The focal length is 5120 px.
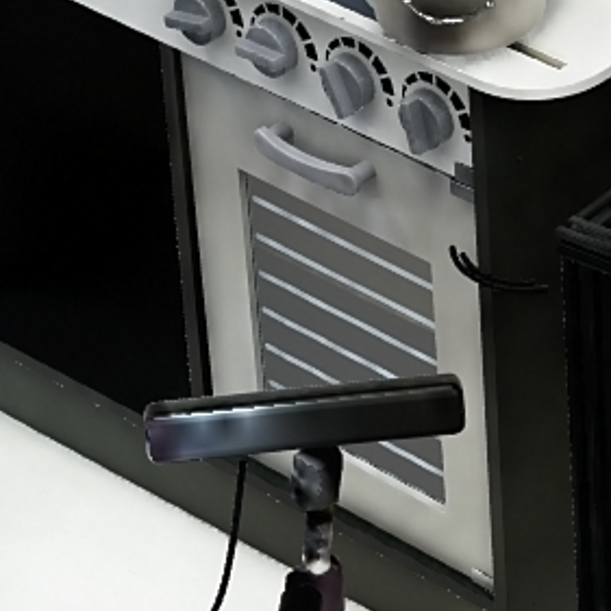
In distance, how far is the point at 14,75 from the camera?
390.4cm

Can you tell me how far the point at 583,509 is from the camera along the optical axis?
3.356m

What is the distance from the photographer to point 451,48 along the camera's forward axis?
3.328 m

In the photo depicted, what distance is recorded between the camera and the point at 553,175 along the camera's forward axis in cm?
342.2

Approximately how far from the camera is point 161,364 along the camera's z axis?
3850 millimetres

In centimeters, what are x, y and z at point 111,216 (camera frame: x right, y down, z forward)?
(-15.2, -7.0, 402.5)

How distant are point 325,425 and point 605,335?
1.685 feet

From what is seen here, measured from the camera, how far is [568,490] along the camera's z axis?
3.571 metres

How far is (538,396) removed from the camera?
137.91 inches

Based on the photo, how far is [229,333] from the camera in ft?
12.091

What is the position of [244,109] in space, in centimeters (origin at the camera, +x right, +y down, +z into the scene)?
(-4.2, -13.5, 354.7)

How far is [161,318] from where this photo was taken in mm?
3901

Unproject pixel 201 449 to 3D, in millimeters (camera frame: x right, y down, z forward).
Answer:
(-57, 79, 2803)
